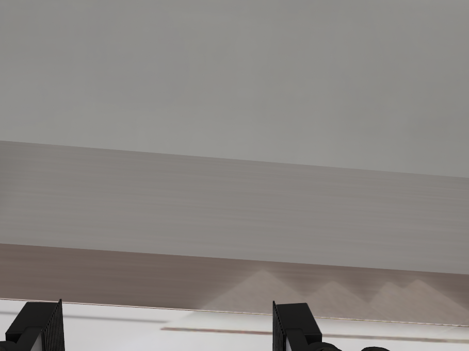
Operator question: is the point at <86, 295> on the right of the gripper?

No

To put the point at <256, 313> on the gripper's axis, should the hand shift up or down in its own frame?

Down

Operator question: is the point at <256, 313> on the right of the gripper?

Yes

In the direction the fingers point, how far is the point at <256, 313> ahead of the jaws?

Roughly 39.1 cm

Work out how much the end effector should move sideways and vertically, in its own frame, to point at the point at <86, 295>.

9.8 cm left; 17.4 cm down

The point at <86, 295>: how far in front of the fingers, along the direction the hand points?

Roughly 39.3 cm

